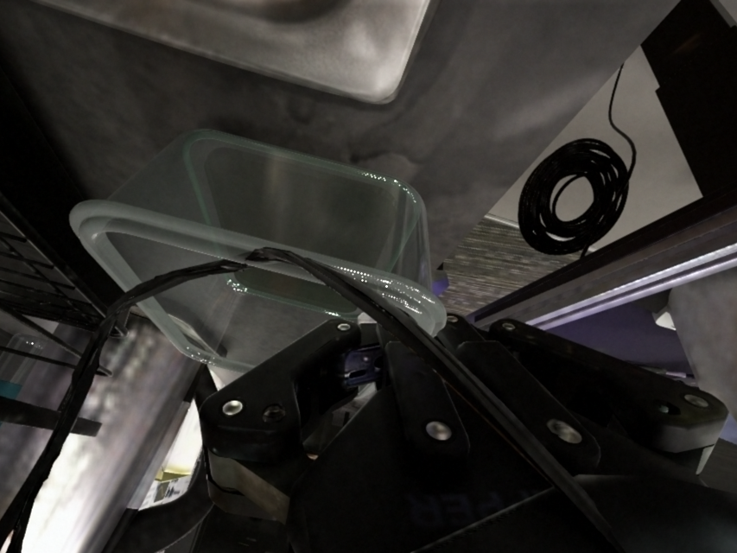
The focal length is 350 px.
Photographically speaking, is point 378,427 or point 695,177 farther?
point 695,177

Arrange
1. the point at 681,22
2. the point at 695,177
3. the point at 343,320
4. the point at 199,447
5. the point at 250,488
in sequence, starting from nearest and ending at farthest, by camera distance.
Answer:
the point at 250,488 < the point at 343,320 < the point at 695,177 < the point at 681,22 < the point at 199,447

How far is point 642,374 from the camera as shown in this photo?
103 millimetres

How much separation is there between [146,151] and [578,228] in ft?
1.695

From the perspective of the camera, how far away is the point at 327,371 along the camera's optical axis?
127mm

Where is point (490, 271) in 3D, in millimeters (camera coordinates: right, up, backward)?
(561, 21, -1696)

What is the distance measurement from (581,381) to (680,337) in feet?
0.943

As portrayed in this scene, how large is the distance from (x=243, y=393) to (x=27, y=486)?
5.0cm

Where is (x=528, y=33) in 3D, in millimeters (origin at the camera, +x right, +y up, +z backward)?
(46, 71, -107)

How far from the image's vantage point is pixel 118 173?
7.36 inches

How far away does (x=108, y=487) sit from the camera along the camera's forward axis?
0.966 feet

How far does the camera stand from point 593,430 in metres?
0.084

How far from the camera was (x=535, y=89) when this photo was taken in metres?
0.120

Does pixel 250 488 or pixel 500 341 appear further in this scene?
pixel 500 341

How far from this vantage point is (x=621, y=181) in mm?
494

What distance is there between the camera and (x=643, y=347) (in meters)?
0.420

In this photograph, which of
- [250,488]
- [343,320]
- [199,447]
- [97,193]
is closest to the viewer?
[250,488]

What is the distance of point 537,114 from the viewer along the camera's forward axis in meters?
0.127

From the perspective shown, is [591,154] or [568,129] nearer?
[591,154]

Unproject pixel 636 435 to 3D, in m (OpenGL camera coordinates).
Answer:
(0.065, -0.039, -0.091)

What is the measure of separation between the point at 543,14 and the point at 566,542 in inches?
4.86

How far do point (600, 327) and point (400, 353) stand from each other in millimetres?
387

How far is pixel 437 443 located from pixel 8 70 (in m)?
0.220
